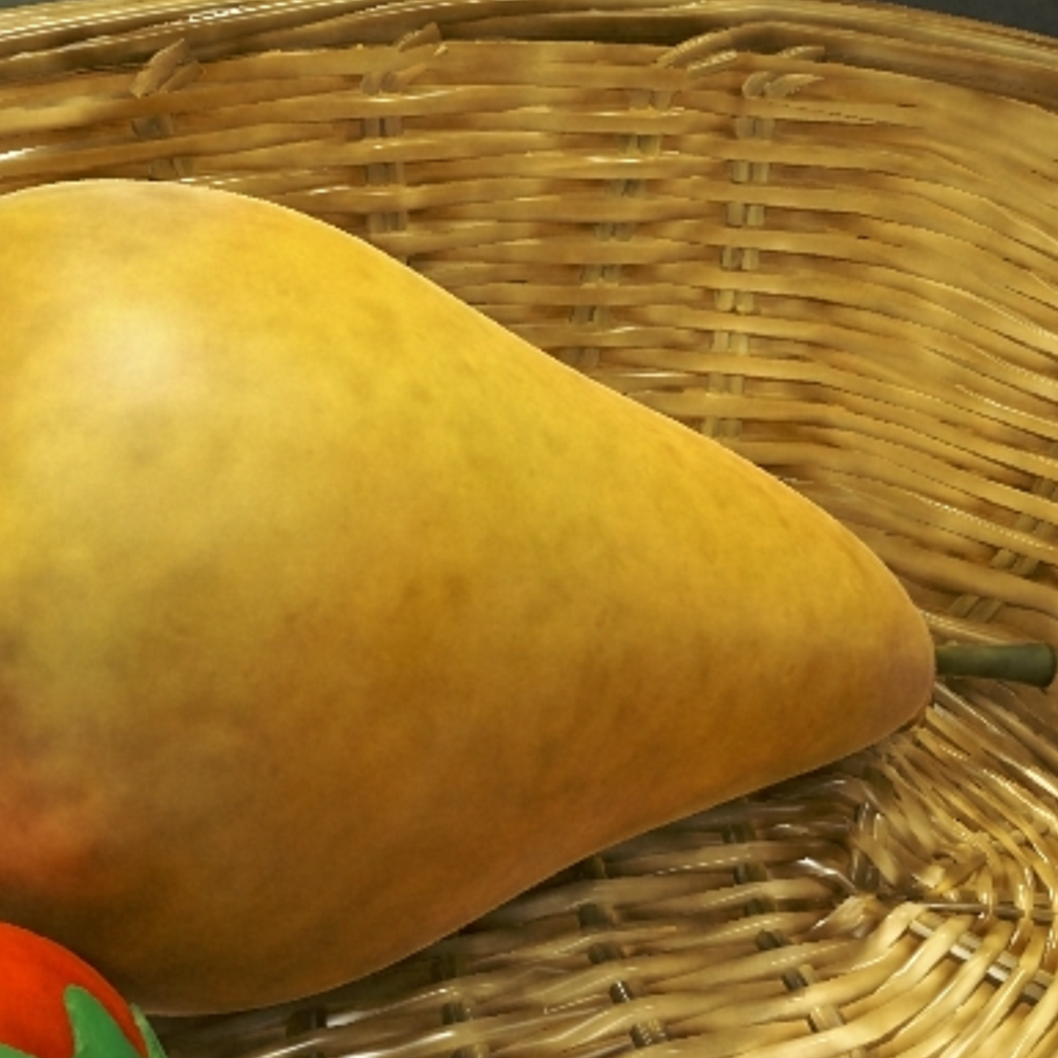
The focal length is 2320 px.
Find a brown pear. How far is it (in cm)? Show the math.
Pixel: (372, 682)
Endpoints: (153, 1013), (533, 346)
Size in pixels = √((533 − 153)² + (1013 − 346)²) = 768 px
True size ≈ 6.1 cm
Distance = focal length × true size ÷ size in pixels = 2320 × 6.1 ÷ 768 = 18.4 cm
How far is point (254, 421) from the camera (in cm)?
17.0
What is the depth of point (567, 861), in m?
0.196
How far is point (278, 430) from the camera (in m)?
0.170
